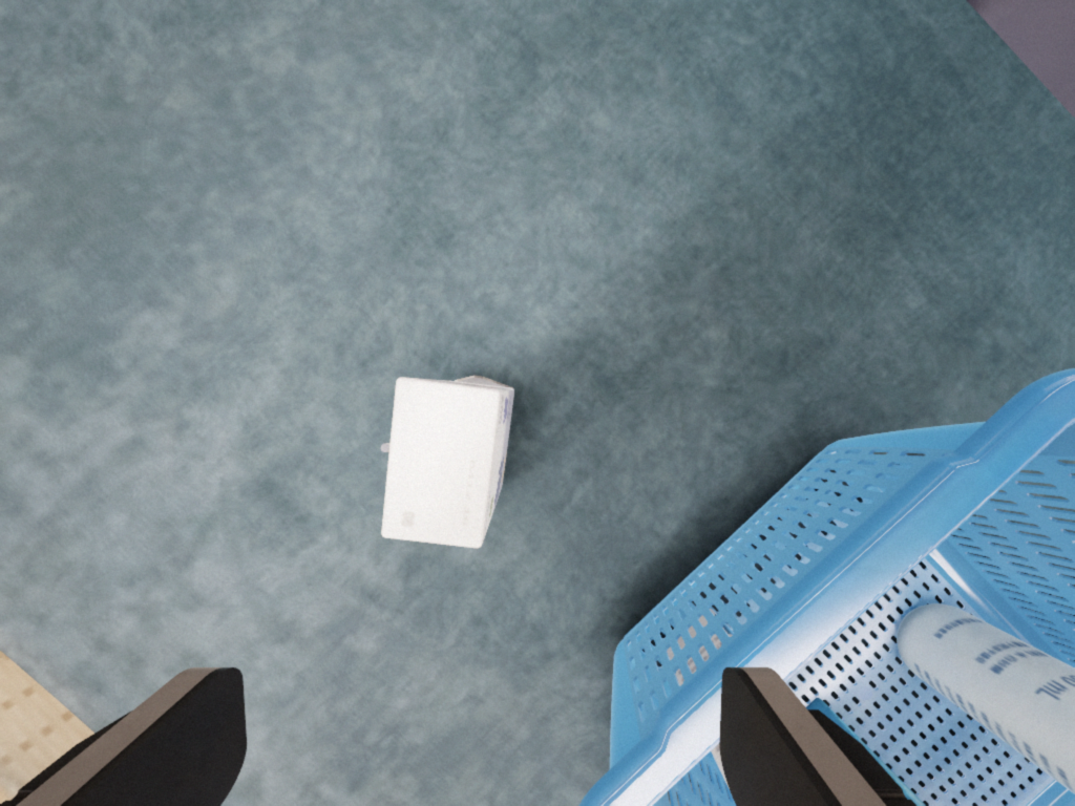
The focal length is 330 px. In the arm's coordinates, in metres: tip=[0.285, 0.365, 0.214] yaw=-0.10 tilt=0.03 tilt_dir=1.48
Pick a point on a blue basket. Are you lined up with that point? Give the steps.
Blue basket: pixel (828, 584)
Going straight down, the gripper lands at: (522, 478)
Offset right in the picture ≈ 0.105 m
Offset up in the picture ≈ -0.007 m
Picture right, in the arm's axes = (cos(yaw), sin(yaw)) = (cos(-0.10), sin(-0.10)) = (0.995, -0.100)
Picture up, in the arm's axes = (-sin(yaw), cos(yaw)) = (0.100, 0.995)
Move = offset right · picture right + offset up · picture up = 0.105 · (0.995, -0.100) + (-0.007) · (0.100, 0.995) = (0.104, -0.017) m
New position = tip + move = (0.285, 0.365) + (0.104, -0.017) = (0.389, 0.348) m
Distance to move = √(0.104² + (-0.017)²) = 0.105 m
Lined up (within 0.02 m)? 0.105 ≥ 0.02, so no
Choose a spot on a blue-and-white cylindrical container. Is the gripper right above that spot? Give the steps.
Blue-and-white cylindrical container: pixel (1009, 680)
Going straight down, the gripper lands at: (522, 478)
Offset right in the picture ≈ 0.241 m
Offset up in the picture ≈ -0.085 m
Picture right, in the arm's axes = (cos(yaw), sin(yaw)) = (cos(-0.10), sin(-0.10)) = (0.995, -0.100)
Picture up, in the arm's axes = (-sin(yaw), cos(yaw)) = (0.100, 0.995)
Move = offset right · picture right + offset up · picture up = 0.241 · (0.995, -0.100) + (-0.085) · (0.100, 0.995) = (0.231, -0.109) m
New position = tip + move = (0.285, 0.365) + (0.231, -0.109) = (0.516, 0.256) m
Distance to move = √(0.231² + (-0.109)²) = 0.255 m
Lined up (within 0.02 m)? 0.255 ≥ 0.02, so no
